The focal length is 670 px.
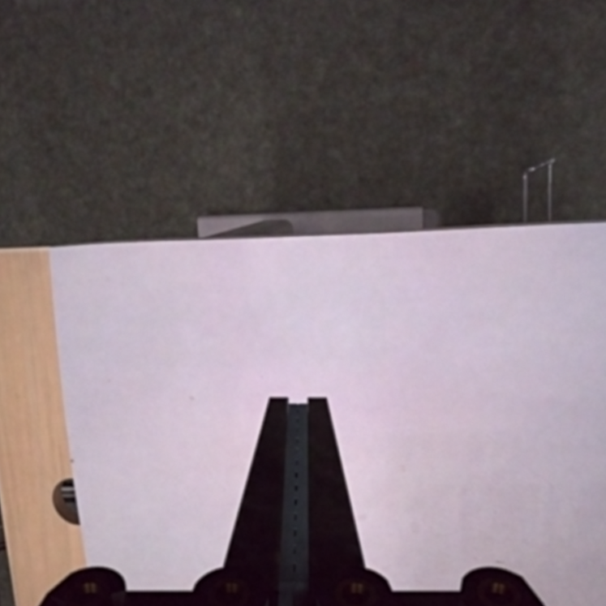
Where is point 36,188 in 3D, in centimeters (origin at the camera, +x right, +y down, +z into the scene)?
(-50.5, -21.7, 126.6)

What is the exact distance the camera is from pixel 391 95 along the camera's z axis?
110.1 cm

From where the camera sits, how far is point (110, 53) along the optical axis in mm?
1186

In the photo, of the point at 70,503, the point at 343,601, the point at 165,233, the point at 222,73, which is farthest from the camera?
the point at 70,503

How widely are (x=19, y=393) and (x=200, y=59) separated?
734 mm

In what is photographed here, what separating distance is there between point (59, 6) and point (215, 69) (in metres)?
0.310

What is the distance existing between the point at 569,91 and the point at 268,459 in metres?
1.069

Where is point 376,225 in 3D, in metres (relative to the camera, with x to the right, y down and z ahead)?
(0.122, -0.128, 1.109)

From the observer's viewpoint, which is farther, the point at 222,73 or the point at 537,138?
the point at 222,73

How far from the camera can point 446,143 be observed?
1.098 m

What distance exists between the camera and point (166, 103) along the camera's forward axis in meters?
1.182

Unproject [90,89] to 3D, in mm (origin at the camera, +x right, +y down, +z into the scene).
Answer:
(-385, -386, 1206)

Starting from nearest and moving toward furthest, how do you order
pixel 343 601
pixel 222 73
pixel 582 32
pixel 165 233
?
pixel 343 601, pixel 582 32, pixel 222 73, pixel 165 233

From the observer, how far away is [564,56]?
103.7 cm

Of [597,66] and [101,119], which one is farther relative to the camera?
[101,119]

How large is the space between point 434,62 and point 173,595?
43.09 inches

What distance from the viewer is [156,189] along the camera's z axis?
121.7cm

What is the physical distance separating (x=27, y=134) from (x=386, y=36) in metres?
0.682

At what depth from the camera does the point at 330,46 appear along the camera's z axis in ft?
3.628

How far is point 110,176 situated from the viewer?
1230mm

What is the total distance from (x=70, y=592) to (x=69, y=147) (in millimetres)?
1254

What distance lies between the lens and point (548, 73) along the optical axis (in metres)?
1.046

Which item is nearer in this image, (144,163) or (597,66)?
(597,66)
